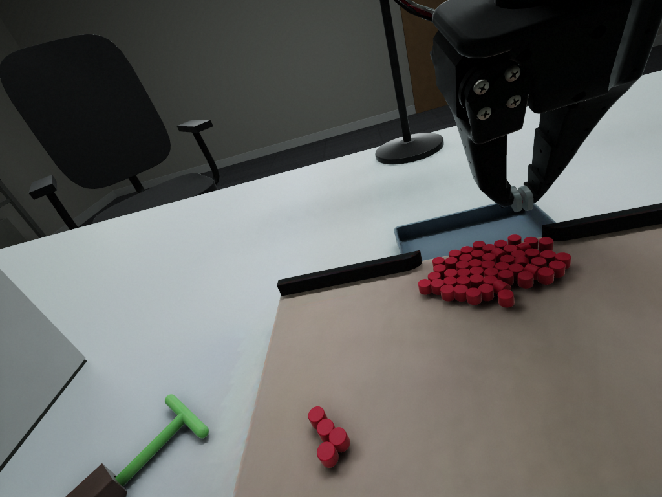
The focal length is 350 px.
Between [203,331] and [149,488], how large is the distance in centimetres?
8.8

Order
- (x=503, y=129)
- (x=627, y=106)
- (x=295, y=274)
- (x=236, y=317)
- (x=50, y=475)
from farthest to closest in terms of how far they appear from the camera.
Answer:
1. (x=627, y=106)
2. (x=295, y=274)
3. (x=236, y=317)
4. (x=50, y=475)
5. (x=503, y=129)

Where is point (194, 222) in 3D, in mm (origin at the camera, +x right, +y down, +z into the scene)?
(-146, -28, 377)

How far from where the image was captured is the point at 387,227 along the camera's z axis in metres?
0.256

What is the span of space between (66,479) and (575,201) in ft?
1.000

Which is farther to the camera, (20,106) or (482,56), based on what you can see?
(20,106)

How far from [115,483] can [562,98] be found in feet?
0.709

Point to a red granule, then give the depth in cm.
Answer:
(324, 454), 10.8 cm

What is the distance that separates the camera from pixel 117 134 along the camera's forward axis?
1.516 m

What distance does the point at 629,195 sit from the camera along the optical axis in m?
0.210

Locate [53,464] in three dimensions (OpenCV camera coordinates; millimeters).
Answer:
(-128, 100, 162)

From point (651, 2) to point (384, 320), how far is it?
13.9cm

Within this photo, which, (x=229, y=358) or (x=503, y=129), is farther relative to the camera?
(x=229, y=358)

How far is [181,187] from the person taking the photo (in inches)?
58.91

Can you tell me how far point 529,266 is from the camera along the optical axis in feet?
0.488

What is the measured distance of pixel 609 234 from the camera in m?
0.162

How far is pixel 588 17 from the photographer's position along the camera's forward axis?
0.102 meters

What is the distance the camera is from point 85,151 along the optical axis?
1464mm
